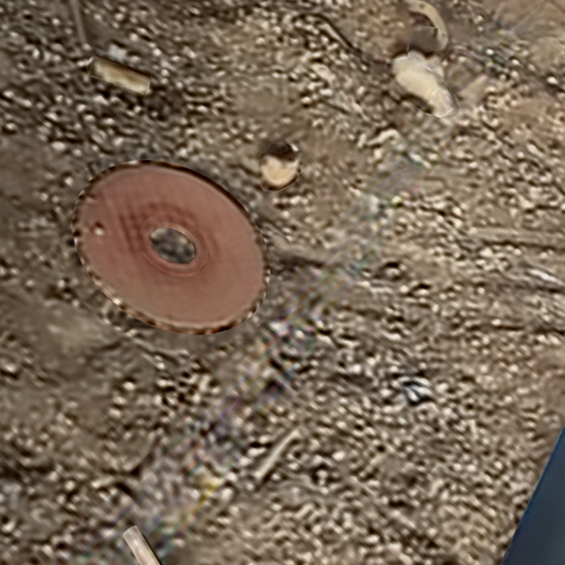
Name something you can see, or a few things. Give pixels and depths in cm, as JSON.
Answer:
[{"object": "reddish-brown disc", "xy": [166, 298], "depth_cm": 62.3}]

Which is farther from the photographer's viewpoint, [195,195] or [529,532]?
[195,195]

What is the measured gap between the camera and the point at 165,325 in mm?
617

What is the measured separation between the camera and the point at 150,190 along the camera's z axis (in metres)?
0.646

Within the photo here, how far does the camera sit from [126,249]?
0.629 metres

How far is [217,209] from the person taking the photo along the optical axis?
65.4cm

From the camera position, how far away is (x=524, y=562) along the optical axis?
0.599 meters

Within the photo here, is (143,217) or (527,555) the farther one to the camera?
(143,217)

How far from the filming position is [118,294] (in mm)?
616

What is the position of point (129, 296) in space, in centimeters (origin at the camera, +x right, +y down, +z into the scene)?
(-4.8, 0.4, 61.7)

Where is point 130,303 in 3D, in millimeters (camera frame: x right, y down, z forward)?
(-47, 7, 616)

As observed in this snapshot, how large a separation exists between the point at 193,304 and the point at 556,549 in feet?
0.445

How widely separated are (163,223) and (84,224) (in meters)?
0.028

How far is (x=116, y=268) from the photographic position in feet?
2.039

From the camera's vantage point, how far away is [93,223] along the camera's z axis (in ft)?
2.061

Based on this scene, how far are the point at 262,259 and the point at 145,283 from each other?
4.6 centimetres

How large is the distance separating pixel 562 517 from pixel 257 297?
0.119 m

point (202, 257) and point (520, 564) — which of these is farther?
point (202, 257)
